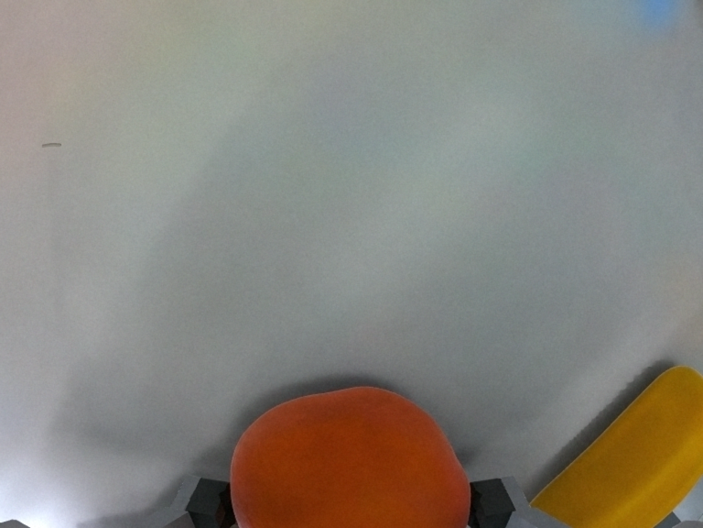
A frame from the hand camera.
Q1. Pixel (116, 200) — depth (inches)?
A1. Approximately 3.8 in.

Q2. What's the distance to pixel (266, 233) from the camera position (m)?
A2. It's about 0.099 m away.

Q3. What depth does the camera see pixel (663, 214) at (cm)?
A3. 9.8 cm or so.

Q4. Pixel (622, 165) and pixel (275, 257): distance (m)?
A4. My estimate is 0.119 m.

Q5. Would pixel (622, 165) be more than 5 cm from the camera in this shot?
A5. Yes.

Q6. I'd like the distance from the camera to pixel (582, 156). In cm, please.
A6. Roughly 9.5 cm.

